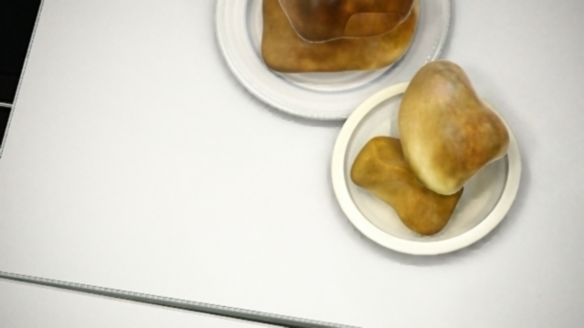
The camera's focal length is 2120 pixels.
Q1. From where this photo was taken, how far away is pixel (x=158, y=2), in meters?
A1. 1.75

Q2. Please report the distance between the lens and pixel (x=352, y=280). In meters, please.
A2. 1.64

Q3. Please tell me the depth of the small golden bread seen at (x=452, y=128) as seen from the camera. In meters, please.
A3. 1.60

